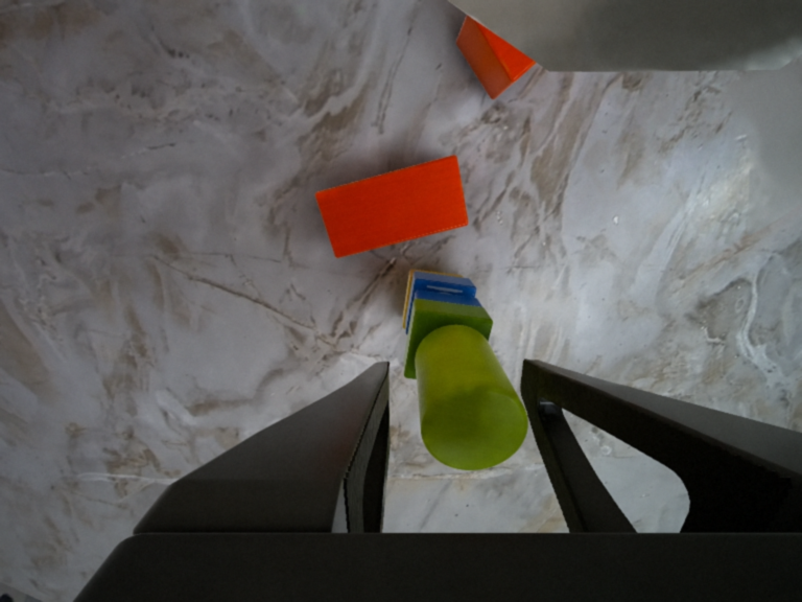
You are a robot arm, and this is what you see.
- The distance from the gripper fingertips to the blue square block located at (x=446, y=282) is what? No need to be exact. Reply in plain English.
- Distance from the fingertips to the blue square block located at (x=446, y=282): 5 centimeters.
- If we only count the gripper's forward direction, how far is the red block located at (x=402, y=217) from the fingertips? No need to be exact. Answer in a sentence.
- Along the tool axis, the red block located at (x=402, y=217) sits beyond the tool tip by 4 centimeters.
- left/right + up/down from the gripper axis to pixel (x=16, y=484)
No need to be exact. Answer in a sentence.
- To line the gripper up with pixel (x=16, y=484) in its own frame, it should move 28 centimeters to the left and 13 centimeters down.
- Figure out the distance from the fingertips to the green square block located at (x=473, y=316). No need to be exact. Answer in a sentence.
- Distance from the claw tips to the green square block located at (x=473, y=316) is estimated at 2 centimeters.
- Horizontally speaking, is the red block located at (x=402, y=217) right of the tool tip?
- no
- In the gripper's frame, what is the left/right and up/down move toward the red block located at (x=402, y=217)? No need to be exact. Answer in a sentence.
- Aligning the claw with the red block located at (x=402, y=217) in the gripper's own frame takes 2 centimeters to the left and 5 centimeters up.
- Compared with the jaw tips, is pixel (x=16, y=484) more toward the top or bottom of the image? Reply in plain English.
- Pixel (x=16, y=484) is closer to the bottom edge than the jaw tips.
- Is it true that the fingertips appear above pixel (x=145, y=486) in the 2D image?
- Yes.
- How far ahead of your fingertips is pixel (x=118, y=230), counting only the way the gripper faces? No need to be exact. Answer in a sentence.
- The approach depth from the fingertips to pixel (x=118, y=230) is about 7 centimeters.
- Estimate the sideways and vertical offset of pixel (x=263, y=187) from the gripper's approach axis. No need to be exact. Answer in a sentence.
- The sideways and vertical offset from the gripper's axis to pixel (x=263, y=187) is 9 centimeters to the left and 6 centimeters up.
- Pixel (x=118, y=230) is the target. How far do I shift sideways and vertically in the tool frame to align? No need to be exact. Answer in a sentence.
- To line the gripper up with pixel (x=118, y=230) in its own frame, it should move 16 centimeters to the left and 4 centimeters up.
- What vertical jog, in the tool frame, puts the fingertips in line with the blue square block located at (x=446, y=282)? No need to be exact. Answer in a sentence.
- For the arm to point straight at the blue square block located at (x=446, y=282), its up/down shift in the tool frame is 2 centimeters up.
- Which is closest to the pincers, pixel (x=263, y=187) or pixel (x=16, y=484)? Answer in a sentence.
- Of pixel (x=263, y=187) and pixel (x=16, y=484), the one closer to the gripper's fingertips is pixel (x=263, y=187).
